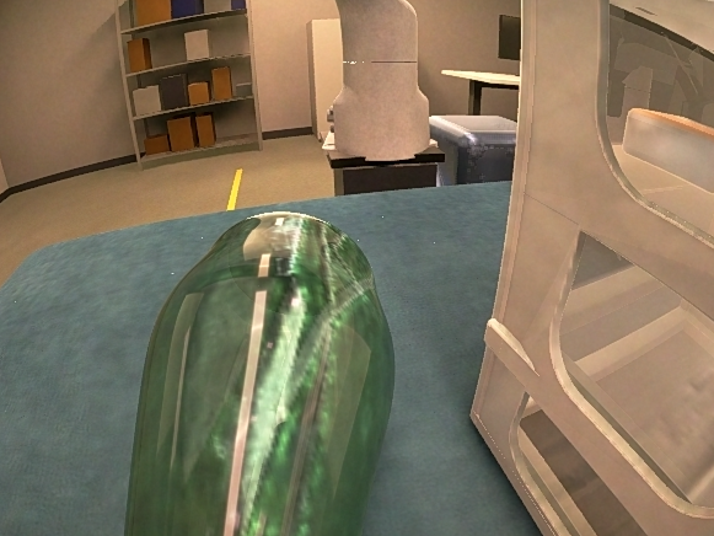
Tell me the distance from the viewpoint to the surface at (x=20, y=464).
Answer:
It's roughly 14.2 centimetres from the lens.
What depth would a depth sensor at the camera report for the surface at (x=332, y=137)?
Answer:
Depth: 64.6 centimetres.
whether the surface at (x=419, y=403) is farther from the viewer than the surface at (x=529, y=512)
Answer:
Yes
Determine the distance from the surface at (x=685, y=260) to the surface at (x=20, y=464).
Answer:
About 29.6 centimetres apart.
What's the camera's distance to the surface at (x=685, y=260)?
Answer:
Approximately 6.5 centimetres.
Please report how much more distance separates the camera from the surface at (x=135, y=389) than from the surface at (x=504, y=462).
Answer:
The surface at (x=135, y=389) is farther by 4.8 centimetres.
